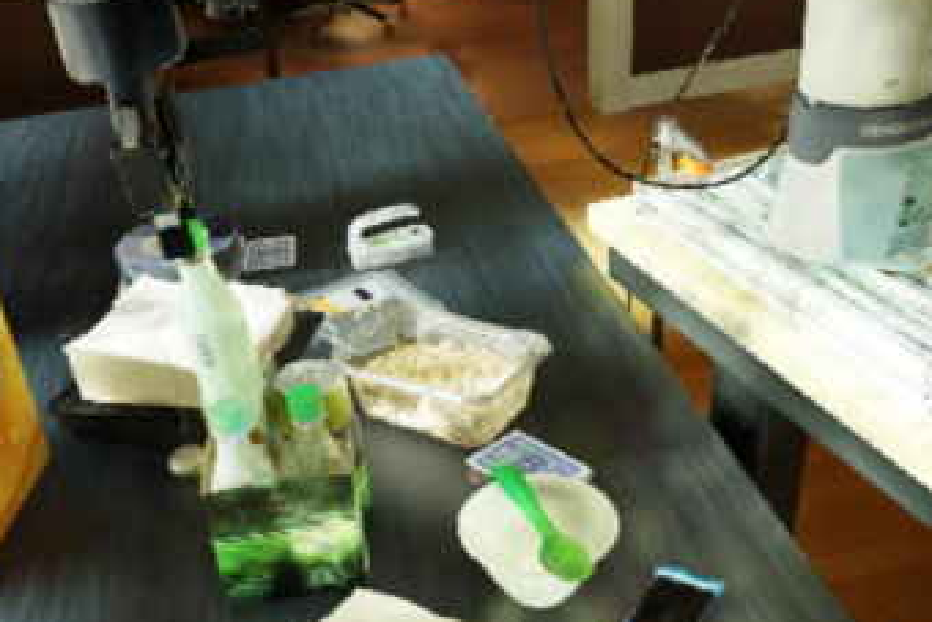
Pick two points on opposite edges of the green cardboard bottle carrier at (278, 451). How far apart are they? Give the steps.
Actual size: about 18.4 cm
Edges: (266, 362), (299, 596)
Size in the image = sqrt((299 - 266)^2 + (596 - 362)^2) = 236 px
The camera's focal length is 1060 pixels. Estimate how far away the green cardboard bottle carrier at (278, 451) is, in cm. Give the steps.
Distance from the camera = focal length * actual size / size in the image = 1060 * 18.4 / 236 = 82.6 cm
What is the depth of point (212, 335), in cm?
75.9
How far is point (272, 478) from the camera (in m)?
0.77
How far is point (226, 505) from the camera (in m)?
0.77
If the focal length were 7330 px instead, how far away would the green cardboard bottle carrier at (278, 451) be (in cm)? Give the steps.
Distance from the camera = focal length * actual size / size in the image = 7330 * 18.4 / 236 = 571.5 cm
